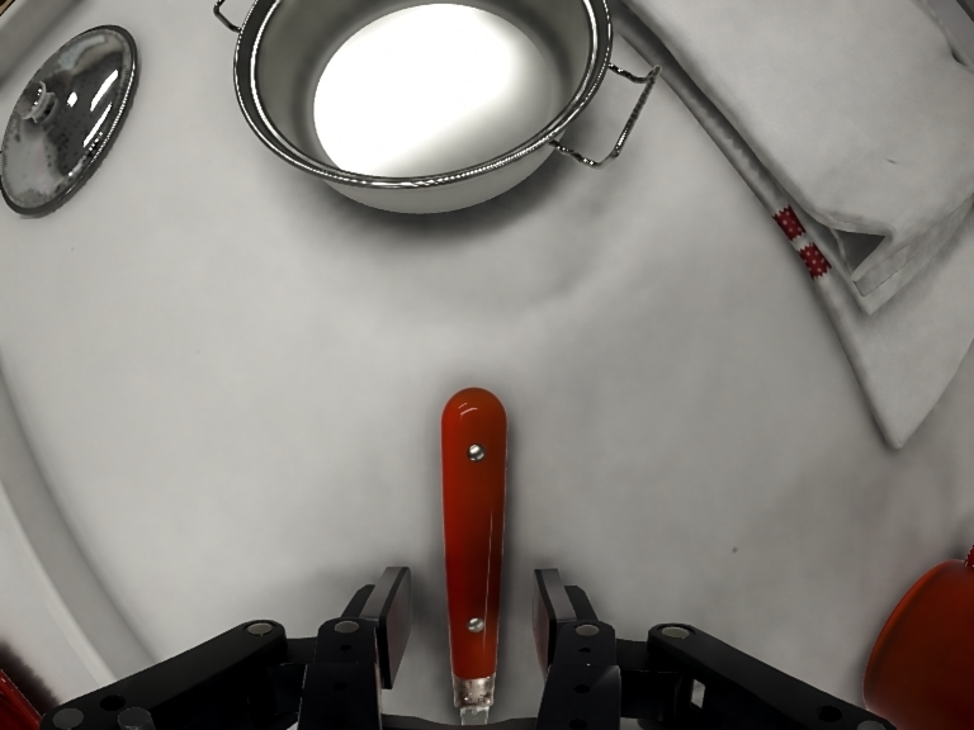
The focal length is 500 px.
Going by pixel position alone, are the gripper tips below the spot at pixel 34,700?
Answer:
No.
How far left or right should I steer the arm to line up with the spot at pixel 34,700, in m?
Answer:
Looks like 0.238m to the left.
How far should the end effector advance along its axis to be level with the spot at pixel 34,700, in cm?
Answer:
Approx. 0.6cm.
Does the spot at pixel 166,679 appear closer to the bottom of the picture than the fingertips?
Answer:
Yes.
